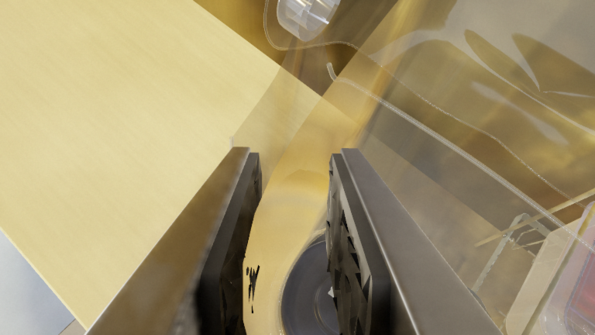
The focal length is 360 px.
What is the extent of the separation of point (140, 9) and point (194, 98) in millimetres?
223

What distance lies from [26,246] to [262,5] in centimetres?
46.4

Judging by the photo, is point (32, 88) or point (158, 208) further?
point (32, 88)

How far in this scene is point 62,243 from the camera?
473mm

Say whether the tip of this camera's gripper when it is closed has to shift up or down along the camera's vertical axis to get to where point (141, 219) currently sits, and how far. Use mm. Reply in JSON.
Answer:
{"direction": "down", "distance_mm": 64}

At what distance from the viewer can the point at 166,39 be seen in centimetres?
62.5

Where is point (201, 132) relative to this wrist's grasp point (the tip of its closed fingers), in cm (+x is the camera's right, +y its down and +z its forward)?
(-14.8, -6.3, 47.4)

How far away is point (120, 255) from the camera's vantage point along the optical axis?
47.2 centimetres

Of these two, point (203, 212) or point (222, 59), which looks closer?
point (203, 212)

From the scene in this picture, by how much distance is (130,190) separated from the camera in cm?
50.9

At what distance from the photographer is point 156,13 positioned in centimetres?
64.8

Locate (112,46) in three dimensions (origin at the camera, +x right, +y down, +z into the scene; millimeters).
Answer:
(-316, -206, 611)

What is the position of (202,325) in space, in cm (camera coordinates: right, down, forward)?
(-1.0, 1.7, 3.8)

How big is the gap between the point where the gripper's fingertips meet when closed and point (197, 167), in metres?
0.47

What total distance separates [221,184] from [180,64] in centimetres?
60.4

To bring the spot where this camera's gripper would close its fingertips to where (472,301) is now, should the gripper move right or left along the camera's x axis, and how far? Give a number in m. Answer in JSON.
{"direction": "right", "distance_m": 0.017}

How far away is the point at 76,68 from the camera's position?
1.928ft

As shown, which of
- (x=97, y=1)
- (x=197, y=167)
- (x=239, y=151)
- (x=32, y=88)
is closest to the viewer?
(x=239, y=151)

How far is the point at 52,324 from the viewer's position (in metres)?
1.05

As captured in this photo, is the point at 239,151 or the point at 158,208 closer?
the point at 239,151

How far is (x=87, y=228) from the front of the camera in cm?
48.3

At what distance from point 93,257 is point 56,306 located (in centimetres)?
81.0

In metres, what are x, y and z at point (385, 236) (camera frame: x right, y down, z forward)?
(0.011, 0.008, 0.043)

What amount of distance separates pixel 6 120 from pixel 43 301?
78.1 cm

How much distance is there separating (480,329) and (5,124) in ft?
2.25

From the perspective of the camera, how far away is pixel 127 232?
1.590ft

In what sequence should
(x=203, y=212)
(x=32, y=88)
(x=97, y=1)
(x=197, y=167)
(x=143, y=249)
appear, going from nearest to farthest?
1. (x=203, y=212)
2. (x=143, y=249)
3. (x=197, y=167)
4. (x=32, y=88)
5. (x=97, y=1)
